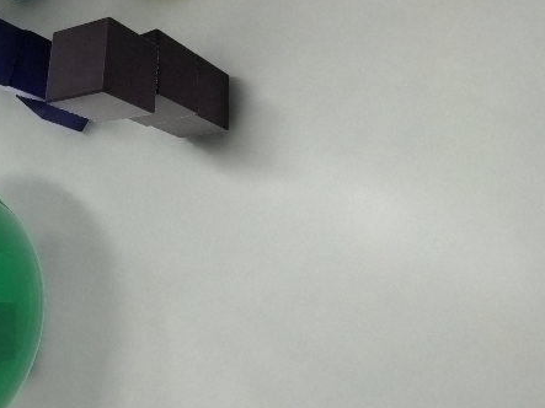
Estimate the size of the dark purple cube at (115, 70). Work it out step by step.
Physical span ≈ 3.5 cm
Edges: (49, 66), (157, 73)
Span in pixels = √((157 - 49)² + (73 - 66)²) = 108 px
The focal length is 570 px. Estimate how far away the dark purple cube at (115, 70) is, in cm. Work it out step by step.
Distance from the camera = focal length × physical span / span in pixels = 570 × 3.5 / 108 = 18.5 cm
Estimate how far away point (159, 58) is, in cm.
20.0
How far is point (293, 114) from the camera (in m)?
0.23
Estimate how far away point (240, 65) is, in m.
0.25
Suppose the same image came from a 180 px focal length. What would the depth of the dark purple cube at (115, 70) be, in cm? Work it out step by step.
Distance from the camera = focal length × physical span / span in pixels = 180 × 3.5 / 108 = 5.8 cm
